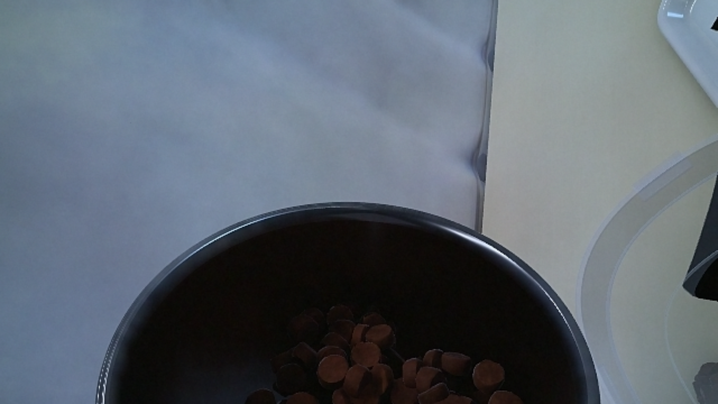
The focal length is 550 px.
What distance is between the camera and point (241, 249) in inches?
4.80

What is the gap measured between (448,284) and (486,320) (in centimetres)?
1.2

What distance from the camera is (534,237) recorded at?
0.387 meters

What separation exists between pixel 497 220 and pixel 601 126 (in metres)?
0.101

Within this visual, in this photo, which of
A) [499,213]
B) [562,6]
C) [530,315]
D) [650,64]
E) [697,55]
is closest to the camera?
[530,315]

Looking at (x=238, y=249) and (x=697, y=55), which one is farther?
(x=697, y=55)

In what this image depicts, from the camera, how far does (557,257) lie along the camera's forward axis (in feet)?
1.196

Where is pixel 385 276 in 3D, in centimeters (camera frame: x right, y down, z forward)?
(0.7, 1.9, 13.8)

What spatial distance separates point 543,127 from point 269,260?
34.3cm

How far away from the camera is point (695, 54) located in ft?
1.066

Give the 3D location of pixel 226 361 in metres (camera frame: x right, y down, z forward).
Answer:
(-0.033, 0.039, 0.135)

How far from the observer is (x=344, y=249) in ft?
0.438

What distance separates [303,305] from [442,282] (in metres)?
0.037

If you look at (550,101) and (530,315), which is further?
(550,101)

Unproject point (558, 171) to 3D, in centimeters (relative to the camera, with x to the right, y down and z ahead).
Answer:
(14.3, -2.2, 39.3)

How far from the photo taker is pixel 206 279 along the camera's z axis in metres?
0.118

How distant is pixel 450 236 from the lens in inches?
4.83

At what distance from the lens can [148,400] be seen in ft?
0.341

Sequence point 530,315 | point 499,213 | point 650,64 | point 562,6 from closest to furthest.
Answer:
point 530,315 < point 650,64 < point 499,213 < point 562,6

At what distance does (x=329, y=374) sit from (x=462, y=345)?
0.036 m

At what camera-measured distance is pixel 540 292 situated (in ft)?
0.353

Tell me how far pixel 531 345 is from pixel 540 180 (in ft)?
1.019
